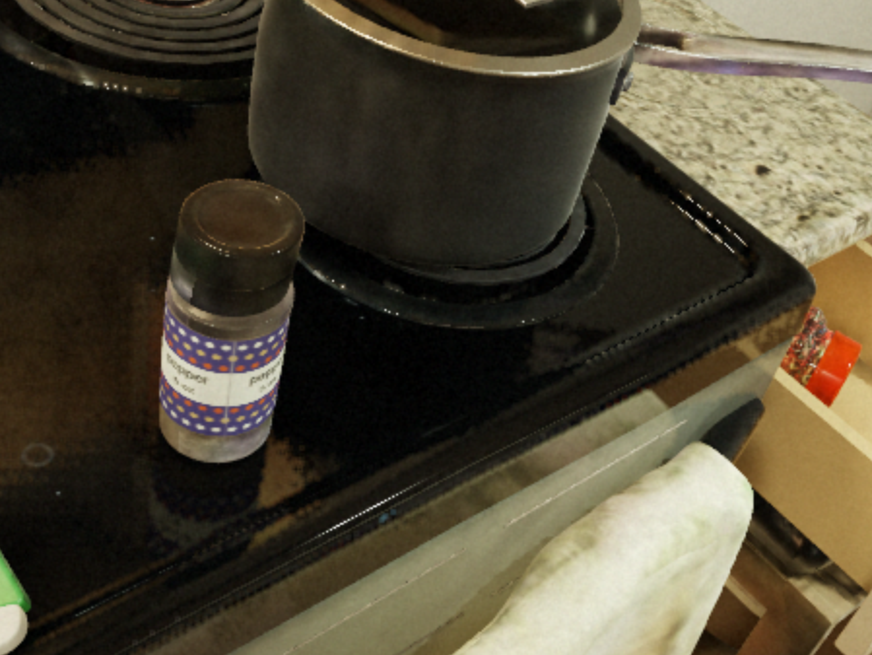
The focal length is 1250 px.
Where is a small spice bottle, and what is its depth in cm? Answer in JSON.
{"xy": [208, 403], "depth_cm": 46.6}
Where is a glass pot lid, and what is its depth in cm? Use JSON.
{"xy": [500, 12], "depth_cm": 53.7}
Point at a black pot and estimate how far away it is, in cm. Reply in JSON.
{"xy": [335, 90], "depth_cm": 53.7}
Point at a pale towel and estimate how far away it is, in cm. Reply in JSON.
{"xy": [649, 551], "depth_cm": 58.5}
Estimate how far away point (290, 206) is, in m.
0.444
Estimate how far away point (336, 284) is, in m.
0.582
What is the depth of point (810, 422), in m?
0.750
